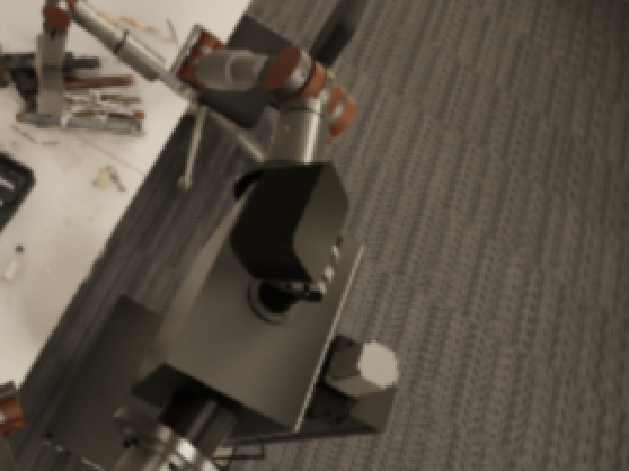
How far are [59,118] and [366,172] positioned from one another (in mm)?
1698

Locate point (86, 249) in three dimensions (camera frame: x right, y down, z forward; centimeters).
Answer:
(-52.6, 3.1, 115.5)

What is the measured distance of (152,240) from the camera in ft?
6.694

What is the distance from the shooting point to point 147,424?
56.7 cm

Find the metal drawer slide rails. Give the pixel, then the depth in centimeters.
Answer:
(120, 125), 130.6 centimeters

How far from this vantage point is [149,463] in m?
0.575

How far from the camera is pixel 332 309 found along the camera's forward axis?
0.711m

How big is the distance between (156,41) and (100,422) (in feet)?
3.504

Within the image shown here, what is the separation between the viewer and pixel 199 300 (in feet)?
2.055

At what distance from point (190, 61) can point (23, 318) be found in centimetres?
66.4

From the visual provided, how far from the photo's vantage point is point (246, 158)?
2.411 m

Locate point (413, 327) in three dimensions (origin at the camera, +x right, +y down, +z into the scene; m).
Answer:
(0.421, 0.427, 2.474)

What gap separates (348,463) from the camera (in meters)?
2.065

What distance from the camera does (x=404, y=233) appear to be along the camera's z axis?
266.9 cm
